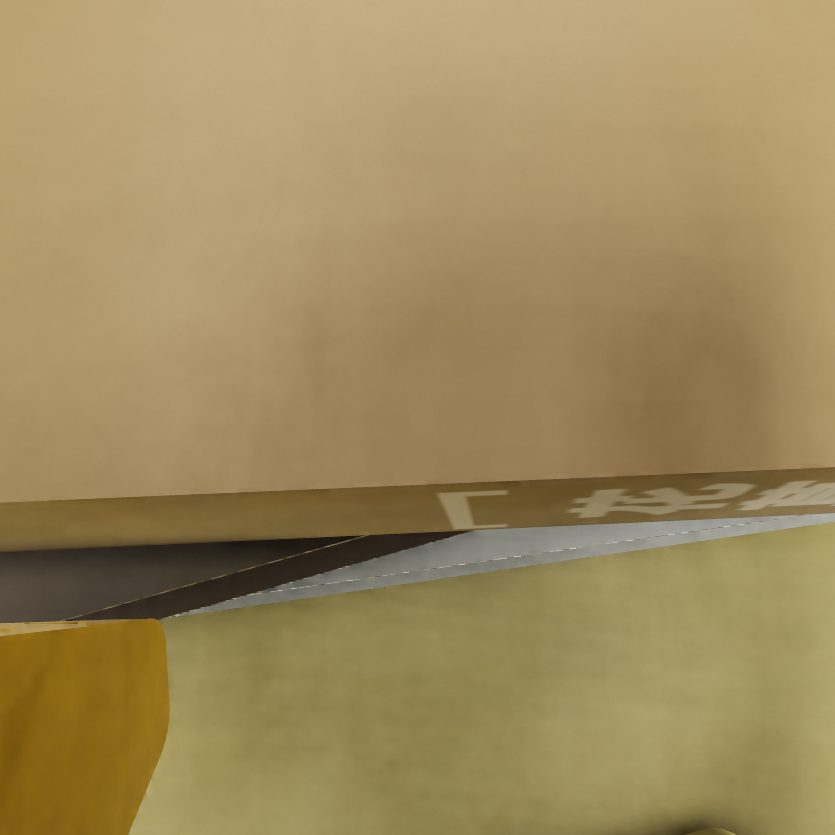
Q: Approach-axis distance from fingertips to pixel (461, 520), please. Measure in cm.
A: Around 1.8 cm to go.
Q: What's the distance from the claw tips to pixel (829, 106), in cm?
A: It's 7.3 cm.
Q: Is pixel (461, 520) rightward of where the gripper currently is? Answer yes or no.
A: no
